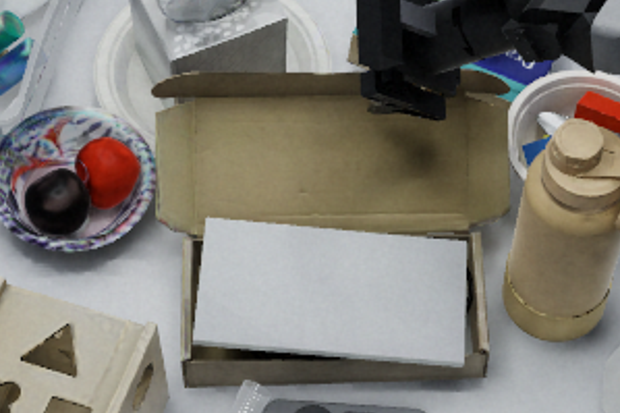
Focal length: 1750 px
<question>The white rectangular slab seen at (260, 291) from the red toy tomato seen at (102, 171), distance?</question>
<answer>About 0.19 metres apart.</answer>
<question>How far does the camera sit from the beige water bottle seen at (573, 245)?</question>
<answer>Somewhere near 1.41 metres.</answer>
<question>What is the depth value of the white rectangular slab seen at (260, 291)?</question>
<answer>Maybe 1.49 metres.</answer>
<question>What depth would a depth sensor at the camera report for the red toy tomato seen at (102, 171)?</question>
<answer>Estimated at 1.55 metres.</answer>
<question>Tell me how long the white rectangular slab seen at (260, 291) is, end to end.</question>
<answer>I make the white rectangular slab seen at (260, 291) about 0.23 metres.</answer>
